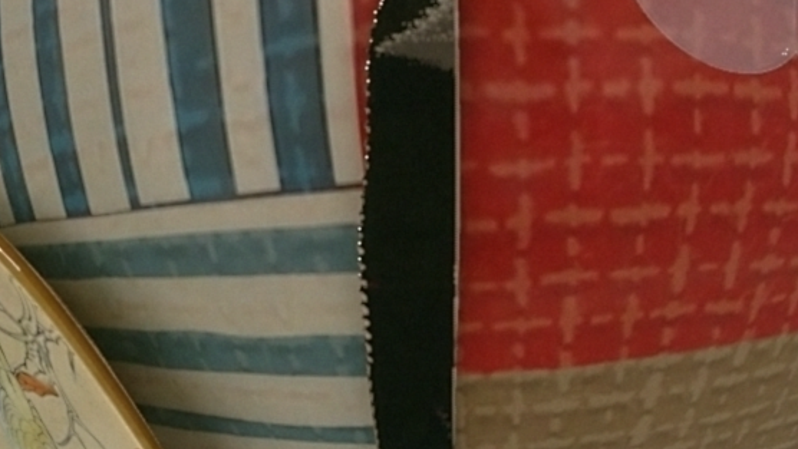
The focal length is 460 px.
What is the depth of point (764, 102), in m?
0.076
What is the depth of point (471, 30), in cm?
7.3
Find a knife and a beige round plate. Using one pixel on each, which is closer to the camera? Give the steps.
Knife: at (389, 214), depth ≈ 8.1 cm
Beige round plate: at (33, 433), depth ≈ 10.4 cm
Depths: 8.1 < 10.4
Closer to the camera: knife
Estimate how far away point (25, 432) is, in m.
0.104
